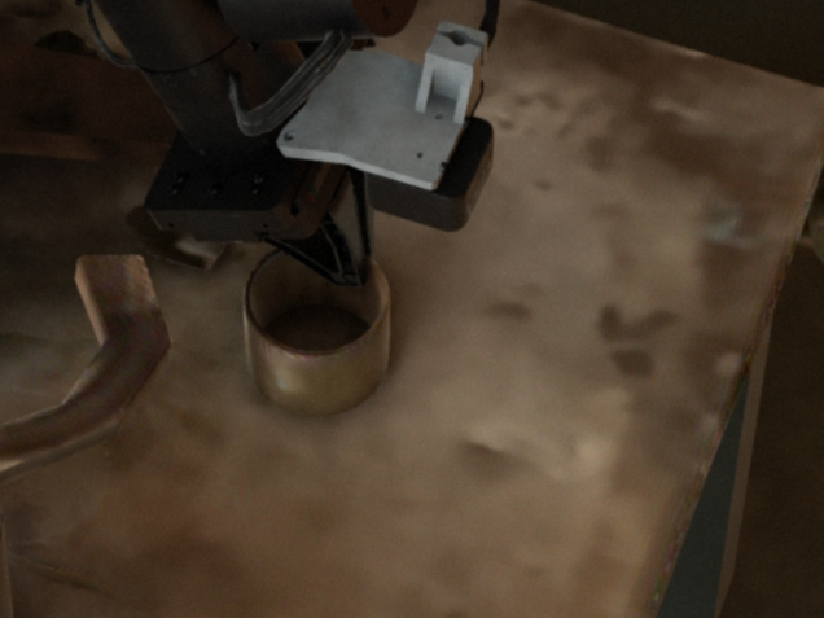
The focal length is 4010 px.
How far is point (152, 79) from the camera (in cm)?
155.3
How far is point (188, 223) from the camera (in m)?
1.58
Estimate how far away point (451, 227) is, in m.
1.56
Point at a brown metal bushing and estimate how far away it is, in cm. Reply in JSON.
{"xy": [312, 377], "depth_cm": 163.3}
